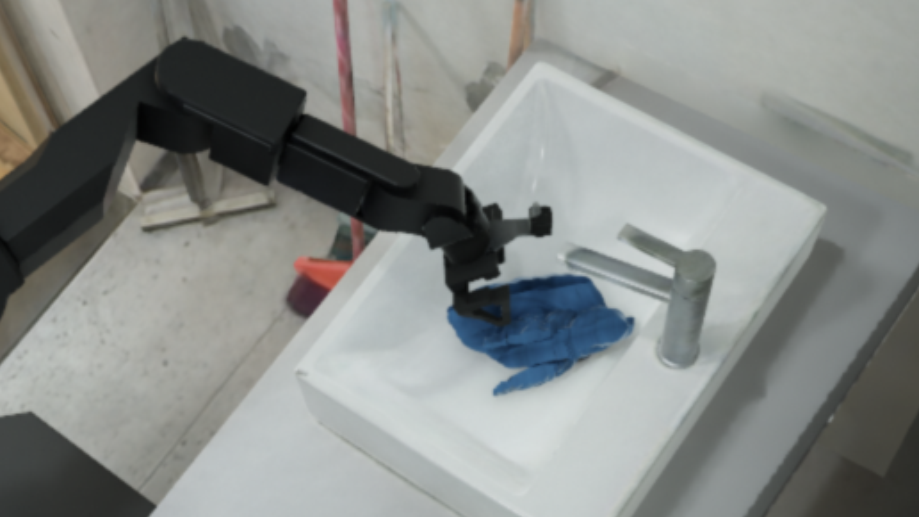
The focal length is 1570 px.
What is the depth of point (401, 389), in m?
1.928
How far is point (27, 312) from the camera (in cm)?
305.3
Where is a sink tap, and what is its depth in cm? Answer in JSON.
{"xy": [679, 341], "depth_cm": 175.5}
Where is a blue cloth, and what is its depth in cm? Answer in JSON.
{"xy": [556, 318], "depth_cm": 191.7}
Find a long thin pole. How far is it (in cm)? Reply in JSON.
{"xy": [387, 104], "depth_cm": 258.6}
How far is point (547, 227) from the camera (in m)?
1.800
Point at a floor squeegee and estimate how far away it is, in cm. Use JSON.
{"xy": [191, 164], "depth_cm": 297.2}
